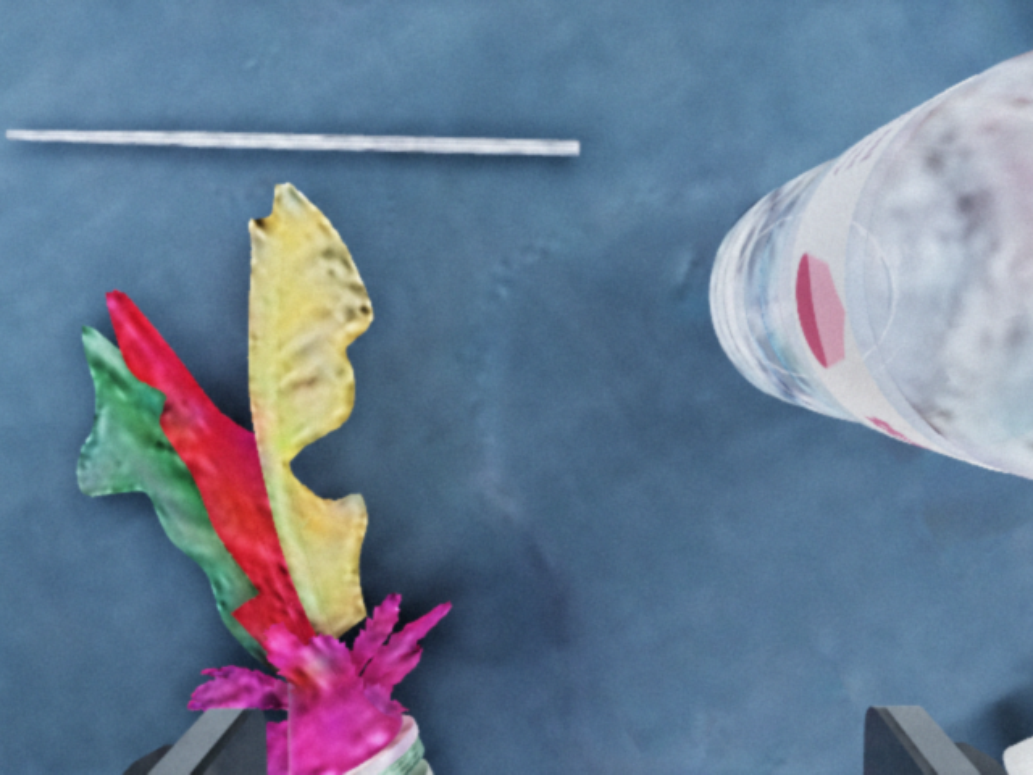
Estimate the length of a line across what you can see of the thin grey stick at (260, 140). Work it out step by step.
True size ≈ 17.7 cm
Edges: (5, 134), (579, 148)
Size in the image = √((579 - 5)² + (148 - 134)²) = 574 px
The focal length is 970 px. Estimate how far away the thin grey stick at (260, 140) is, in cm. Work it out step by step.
Depth = focal length × true size / size in the image = 970 × 17.7 / 574 = 29.9 cm
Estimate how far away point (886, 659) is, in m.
0.309
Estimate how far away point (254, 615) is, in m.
0.291
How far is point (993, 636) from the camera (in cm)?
30.7
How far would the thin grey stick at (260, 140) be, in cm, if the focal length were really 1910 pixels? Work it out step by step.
Depth = focal length × true size / size in the image = 1910 × 17.7 / 574 = 58.9 cm
